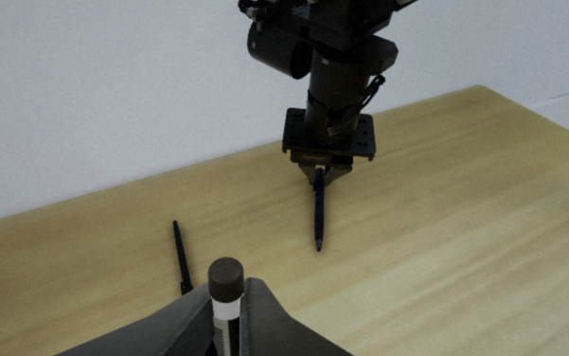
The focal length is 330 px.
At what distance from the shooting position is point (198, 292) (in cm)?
7.7

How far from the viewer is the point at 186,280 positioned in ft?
1.11

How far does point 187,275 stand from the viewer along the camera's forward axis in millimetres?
342

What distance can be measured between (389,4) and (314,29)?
6.1 cm

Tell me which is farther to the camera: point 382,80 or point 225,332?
point 382,80

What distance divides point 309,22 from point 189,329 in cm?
28.7

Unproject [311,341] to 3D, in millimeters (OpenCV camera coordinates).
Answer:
(4, 22, 47)

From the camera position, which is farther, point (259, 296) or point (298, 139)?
point (298, 139)

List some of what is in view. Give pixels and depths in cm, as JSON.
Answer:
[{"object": "black pen", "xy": [186, 283], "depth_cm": 33.6}, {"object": "dark blue pen", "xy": [320, 201], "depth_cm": 42.4}]

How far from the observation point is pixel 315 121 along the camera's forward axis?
0.35 meters

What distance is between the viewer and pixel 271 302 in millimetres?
68

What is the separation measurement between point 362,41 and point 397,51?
3.2 centimetres

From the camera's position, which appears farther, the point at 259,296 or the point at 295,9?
the point at 295,9

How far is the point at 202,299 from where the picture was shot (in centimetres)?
7.0

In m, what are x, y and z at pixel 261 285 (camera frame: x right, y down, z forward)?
(-0.006, 0.027, 0.083)

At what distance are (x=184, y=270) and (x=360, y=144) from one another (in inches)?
9.15

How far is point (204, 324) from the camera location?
0.207 feet

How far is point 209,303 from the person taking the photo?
6.9 cm
